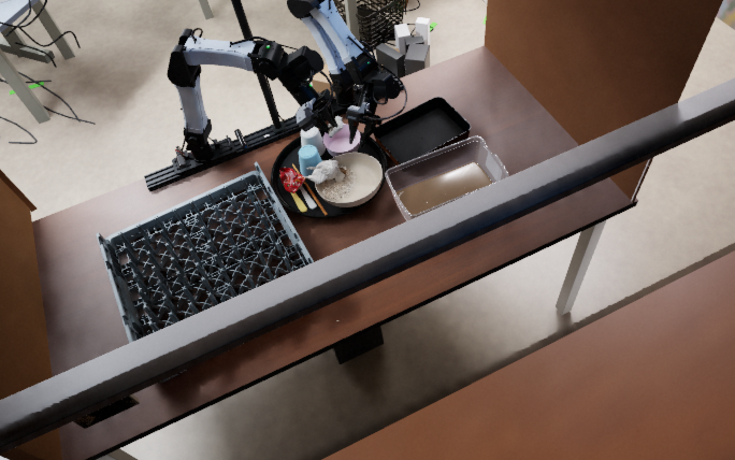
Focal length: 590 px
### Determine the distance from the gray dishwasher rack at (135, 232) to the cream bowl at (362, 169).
About 0.70 meters, straight-line.

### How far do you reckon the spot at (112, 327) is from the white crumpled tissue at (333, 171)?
Best guess: 0.75 meters.

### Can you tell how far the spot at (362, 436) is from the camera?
The spot at (362, 436) sits about 2.12 meters away.

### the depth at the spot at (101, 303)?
The depth is 1.66 meters.

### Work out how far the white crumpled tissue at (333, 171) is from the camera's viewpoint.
Depth: 1.77 meters.

